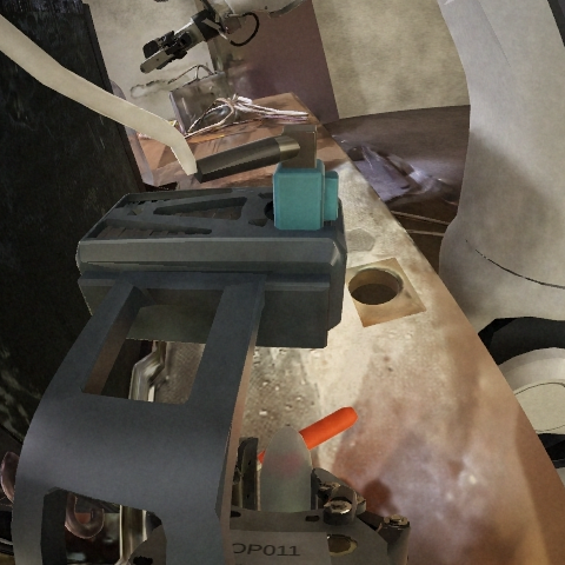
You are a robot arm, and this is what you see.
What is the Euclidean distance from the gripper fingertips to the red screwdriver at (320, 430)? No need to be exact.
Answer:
Around 5 centimetres to the red screwdriver at (320, 430).
